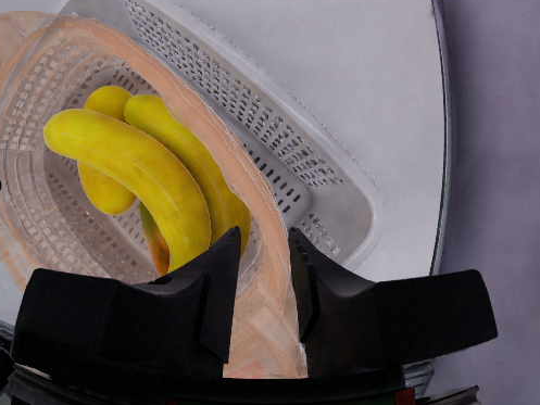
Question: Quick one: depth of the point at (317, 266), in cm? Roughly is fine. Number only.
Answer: 9

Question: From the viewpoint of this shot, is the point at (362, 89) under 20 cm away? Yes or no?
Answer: no

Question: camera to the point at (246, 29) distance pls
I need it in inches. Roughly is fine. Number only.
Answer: 10

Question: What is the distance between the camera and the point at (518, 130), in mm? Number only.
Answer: 211

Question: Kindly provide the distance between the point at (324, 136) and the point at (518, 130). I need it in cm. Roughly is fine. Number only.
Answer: 25

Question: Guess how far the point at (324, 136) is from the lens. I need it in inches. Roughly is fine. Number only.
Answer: 7

